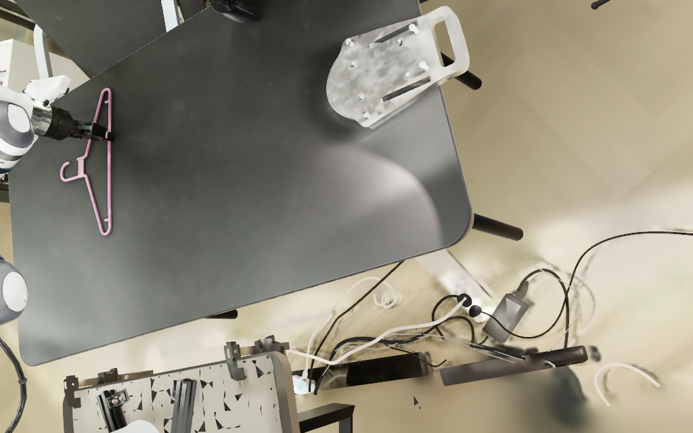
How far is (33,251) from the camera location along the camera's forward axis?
66.13 inches

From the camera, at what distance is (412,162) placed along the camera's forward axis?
3.656 ft

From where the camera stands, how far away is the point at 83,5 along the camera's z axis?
5.830 feet

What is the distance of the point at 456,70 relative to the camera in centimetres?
106.8

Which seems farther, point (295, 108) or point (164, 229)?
point (164, 229)

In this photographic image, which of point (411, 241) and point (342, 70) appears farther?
point (342, 70)

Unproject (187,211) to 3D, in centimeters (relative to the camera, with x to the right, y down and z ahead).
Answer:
(-36.1, -1.2, 139.4)

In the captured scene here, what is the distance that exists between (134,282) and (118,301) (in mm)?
71

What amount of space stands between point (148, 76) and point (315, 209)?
0.623m

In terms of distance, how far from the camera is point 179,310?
4.502 feet

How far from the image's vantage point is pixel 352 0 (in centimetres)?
122.5

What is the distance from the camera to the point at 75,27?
1.850 m

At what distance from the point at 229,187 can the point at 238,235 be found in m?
0.113

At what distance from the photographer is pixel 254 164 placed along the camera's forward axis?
1307mm

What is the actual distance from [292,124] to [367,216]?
27.0 centimetres

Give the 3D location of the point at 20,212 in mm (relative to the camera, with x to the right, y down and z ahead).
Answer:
(-922, -12, 1732)

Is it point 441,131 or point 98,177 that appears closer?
point 441,131
